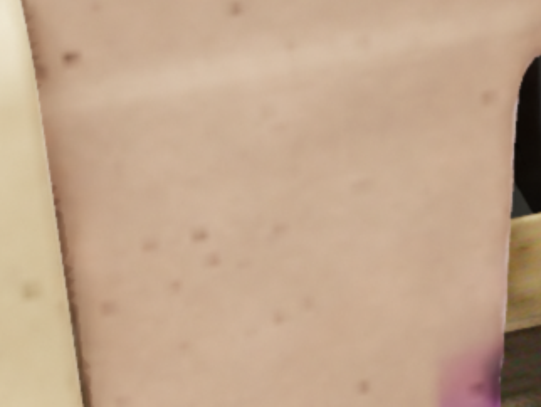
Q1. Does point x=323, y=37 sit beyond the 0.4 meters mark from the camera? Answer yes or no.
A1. Yes.

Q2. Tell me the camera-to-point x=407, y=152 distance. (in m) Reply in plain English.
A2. Depth: 0.814 meters.

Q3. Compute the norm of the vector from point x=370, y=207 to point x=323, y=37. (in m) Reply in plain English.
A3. Estimated: 0.060 meters.

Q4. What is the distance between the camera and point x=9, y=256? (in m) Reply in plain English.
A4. I'd estimate 0.786 meters.

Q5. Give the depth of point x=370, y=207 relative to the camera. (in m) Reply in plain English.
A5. Point x=370, y=207 sits about 0.821 meters away.

